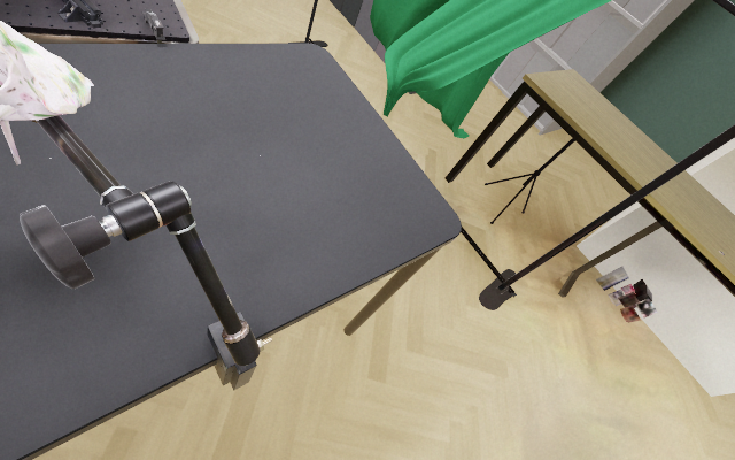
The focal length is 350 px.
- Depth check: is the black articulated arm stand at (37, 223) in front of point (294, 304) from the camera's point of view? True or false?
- True.
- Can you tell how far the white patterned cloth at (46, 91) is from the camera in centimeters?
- 33.0cm.
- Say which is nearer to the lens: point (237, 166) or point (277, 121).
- Point (237, 166).
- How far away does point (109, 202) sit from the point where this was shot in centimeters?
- 31.2cm.
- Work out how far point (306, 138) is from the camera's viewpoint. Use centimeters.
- 78.3cm.
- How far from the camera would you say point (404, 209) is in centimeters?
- 77.3cm.
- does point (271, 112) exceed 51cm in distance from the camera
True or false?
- True.
